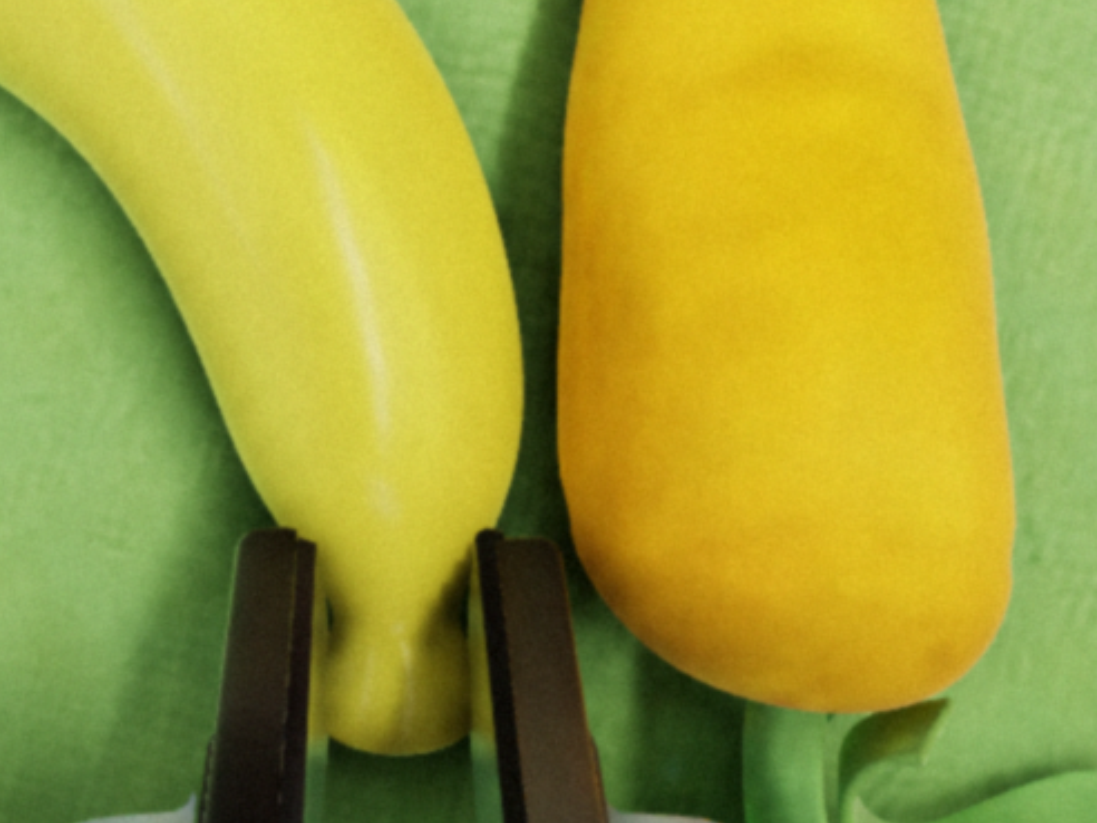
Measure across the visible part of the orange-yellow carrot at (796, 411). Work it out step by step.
Actual size ≈ 3.4 cm
Edge pixels: (559, 466), (1001, 365)
Size in pixels = √((1001 − 559)² + (466 − 365)²) = 453 px
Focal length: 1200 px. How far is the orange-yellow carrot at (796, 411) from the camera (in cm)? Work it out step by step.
Distance = focal length × actual size ÷ size in pixels = 1200 × 3.4 ÷ 453 = 9.0 cm
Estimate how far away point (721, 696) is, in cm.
12.1
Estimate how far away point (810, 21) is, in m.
0.096
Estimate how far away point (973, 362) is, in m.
0.089
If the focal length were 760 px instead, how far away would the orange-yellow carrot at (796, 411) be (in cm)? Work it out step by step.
Distance = focal length × actual size ÷ size in pixels = 760 × 3.4 ÷ 453 = 5.7 cm
